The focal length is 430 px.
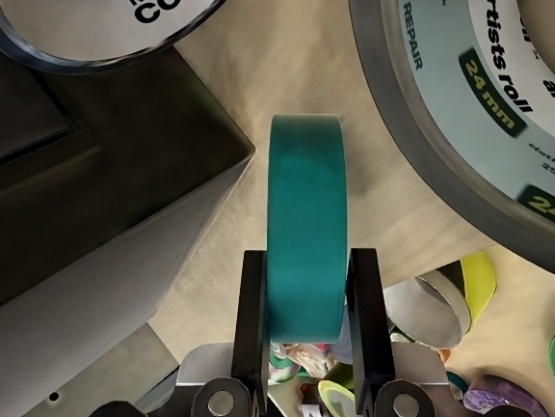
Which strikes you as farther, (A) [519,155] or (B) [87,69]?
(B) [87,69]

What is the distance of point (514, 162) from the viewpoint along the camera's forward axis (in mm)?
75

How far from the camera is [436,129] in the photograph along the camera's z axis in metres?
0.074

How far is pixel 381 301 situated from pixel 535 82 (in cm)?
6.1

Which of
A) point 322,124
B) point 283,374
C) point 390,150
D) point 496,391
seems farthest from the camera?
point 283,374

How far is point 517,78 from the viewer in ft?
0.297

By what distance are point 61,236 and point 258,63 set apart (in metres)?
0.099

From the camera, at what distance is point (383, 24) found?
0.071 metres

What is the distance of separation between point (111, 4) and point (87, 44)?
21mm

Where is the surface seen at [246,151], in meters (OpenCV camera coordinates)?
(-0.014, -0.027, 0.201)

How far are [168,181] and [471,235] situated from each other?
0.390ft

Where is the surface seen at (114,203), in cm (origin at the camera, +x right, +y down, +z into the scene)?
(-6.3, -0.2, 17.1)

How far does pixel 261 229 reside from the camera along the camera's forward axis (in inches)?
9.70

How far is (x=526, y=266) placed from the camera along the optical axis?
0.313 meters

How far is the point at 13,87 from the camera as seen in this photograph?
0.171 meters

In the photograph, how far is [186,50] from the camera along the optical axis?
8.14 inches

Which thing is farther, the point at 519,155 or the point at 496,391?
the point at 496,391

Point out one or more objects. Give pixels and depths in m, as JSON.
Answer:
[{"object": "teal tape", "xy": [318, 308], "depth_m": 0.111}, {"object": "dark gray tape roll", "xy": [485, 160], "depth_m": 0.074}]
